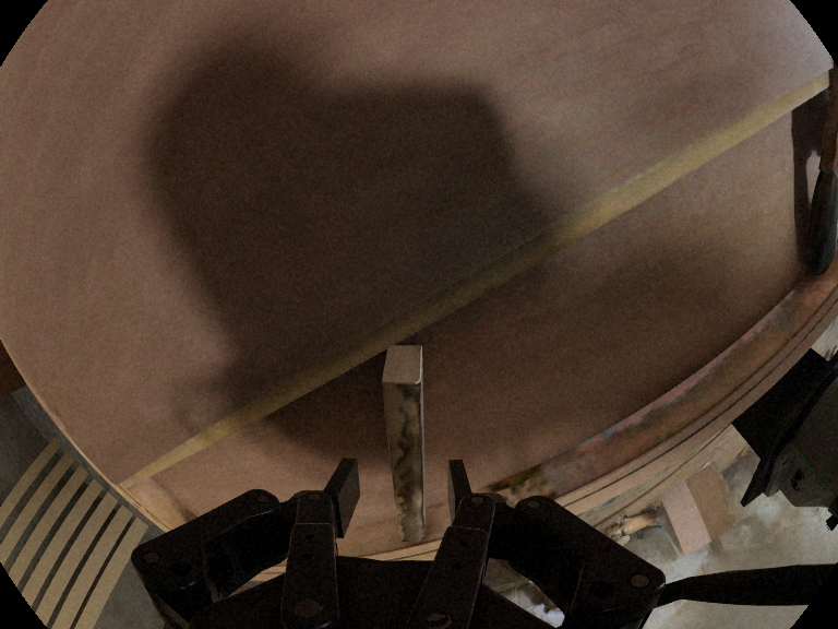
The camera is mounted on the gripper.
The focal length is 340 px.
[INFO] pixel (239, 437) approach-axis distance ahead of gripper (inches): 3
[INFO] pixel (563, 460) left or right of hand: right
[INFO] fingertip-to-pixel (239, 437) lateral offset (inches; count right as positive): -5
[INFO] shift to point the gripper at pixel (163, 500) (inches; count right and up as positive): (-12, -6)
